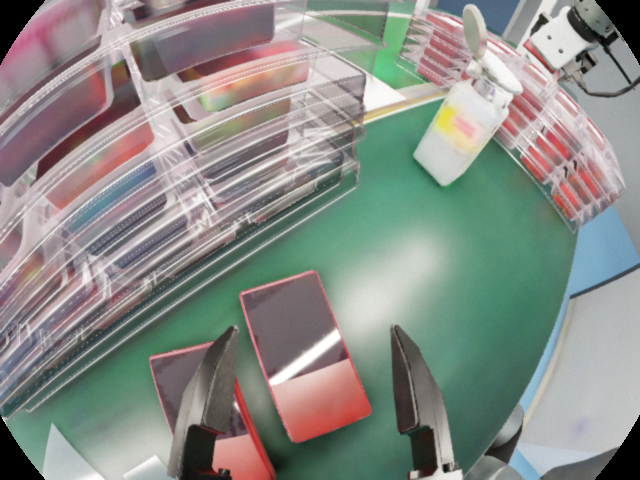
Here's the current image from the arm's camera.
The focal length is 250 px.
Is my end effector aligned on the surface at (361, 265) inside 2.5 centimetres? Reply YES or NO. NO
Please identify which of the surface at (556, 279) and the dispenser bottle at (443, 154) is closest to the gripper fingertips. the dispenser bottle at (443, 154)
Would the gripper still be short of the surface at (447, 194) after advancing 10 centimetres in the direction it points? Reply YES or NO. YES
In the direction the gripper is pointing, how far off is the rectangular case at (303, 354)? 0.9 centimetres
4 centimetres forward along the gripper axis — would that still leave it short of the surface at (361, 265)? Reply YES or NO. YES
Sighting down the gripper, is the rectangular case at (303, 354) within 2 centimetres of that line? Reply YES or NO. NO
